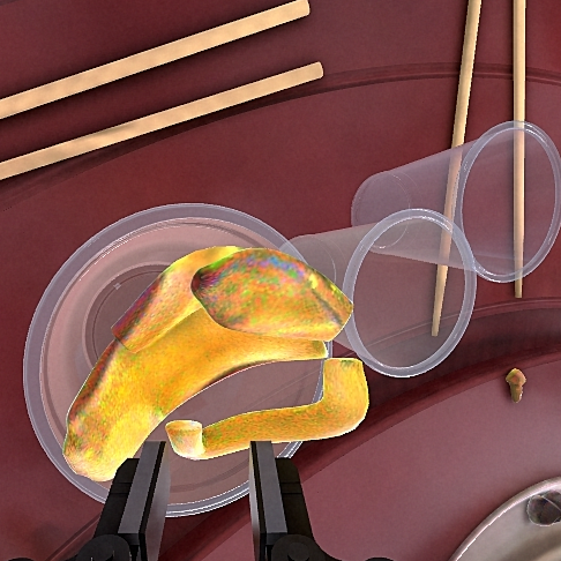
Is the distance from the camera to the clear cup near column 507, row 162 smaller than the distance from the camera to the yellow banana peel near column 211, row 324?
No

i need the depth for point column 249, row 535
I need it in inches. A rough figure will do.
Roughly 8 inches

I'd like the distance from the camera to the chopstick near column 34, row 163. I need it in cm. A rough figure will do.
Roughly 18 centimeters

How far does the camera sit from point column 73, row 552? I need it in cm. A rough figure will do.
Roughly 21 centimeters

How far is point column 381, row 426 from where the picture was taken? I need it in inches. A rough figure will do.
Roughly 10 inches

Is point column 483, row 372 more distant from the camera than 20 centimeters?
Yes

